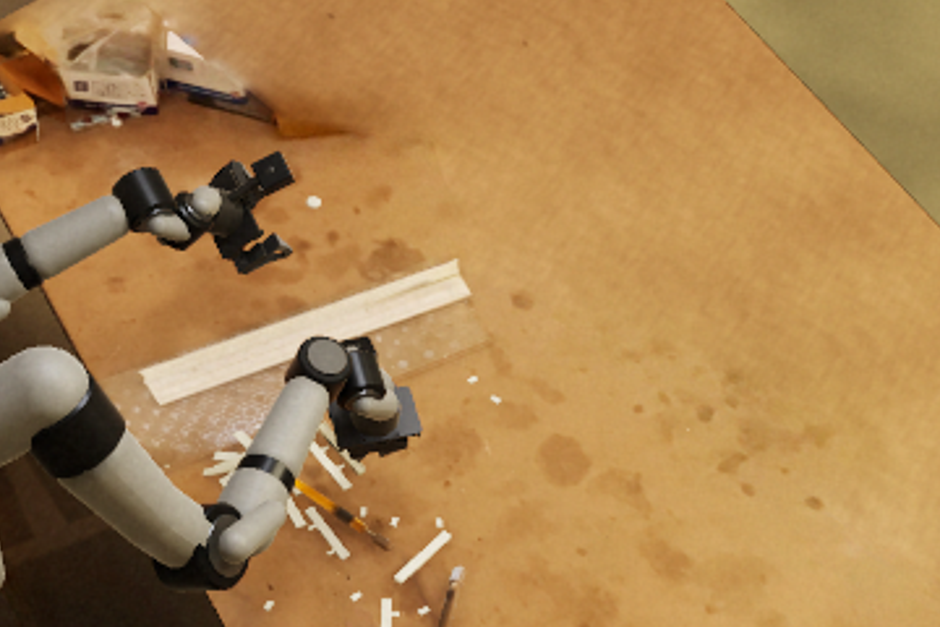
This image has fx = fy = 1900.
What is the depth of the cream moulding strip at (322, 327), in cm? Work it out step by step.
True span ≈ 45.1 cm
Endpoints: (148, 388), (461, 279)
Span in pixels = √((461 - 148)² + (388 - 279)²) = 331 px
Depth = focal length × true span / span in pixels = 1900 × 45.1 / 331 = 258.9 cm
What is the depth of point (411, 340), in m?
2.531
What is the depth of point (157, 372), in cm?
243.2
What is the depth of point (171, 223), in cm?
226.0
